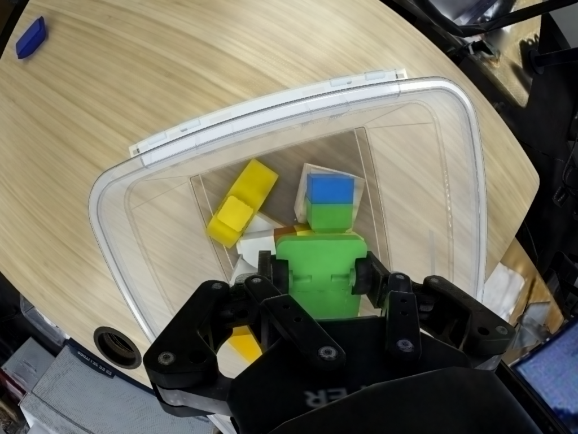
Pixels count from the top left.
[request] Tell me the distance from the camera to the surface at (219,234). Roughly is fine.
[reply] 0.26 m
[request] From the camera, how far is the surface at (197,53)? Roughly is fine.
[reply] 0.23 m
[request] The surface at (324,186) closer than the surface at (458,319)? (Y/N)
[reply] N
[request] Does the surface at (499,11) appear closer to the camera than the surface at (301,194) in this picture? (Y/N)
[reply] N
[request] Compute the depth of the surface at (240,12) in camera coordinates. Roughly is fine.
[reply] 0.22 m
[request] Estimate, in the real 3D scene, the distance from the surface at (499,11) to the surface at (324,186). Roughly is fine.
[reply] 0.59 m
